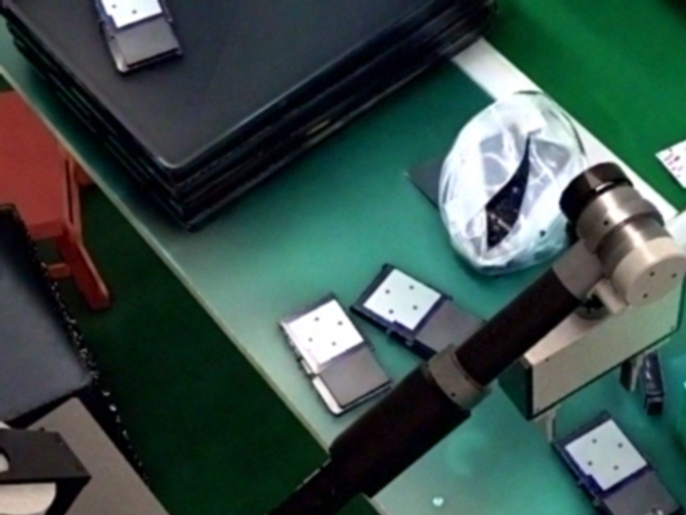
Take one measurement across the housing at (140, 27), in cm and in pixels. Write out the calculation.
Actual span ≈ 6.8 cm
Edges: (106, 39), (172, 18)
Span in pixels = √((172 - 106)² + (39 - 18)²) = 69 px
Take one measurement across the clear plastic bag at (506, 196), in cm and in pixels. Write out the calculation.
Actual span ≈ 18.3 cm
Edges: (483, 273), (538, 91)
Span in pixels = √((538 - 483)² + (273 - 91)²) = 190 px
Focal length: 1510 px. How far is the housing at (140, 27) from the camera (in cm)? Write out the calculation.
Distance = focal length × actual span / span in pixels = 1510 × 6.8 / 69 = 148.8 cm
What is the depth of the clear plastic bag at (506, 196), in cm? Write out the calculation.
Distance = focal length × actual span / span in pixels = 1510 × 18.3 / 190 = 145.4 cm
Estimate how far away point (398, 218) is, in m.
1.497
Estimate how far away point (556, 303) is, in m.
1.038
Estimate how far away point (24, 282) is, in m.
2.025
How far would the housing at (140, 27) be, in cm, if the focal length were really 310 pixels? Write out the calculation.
Distance = focal length × actual span / span in pixels = 310 × 6.8 / 69 = 30.6 cm
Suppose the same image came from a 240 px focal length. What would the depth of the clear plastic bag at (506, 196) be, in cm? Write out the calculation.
Distance = focal length × actual span / span in pixels = 240 × 18.3 / 190 = 23.1 cm
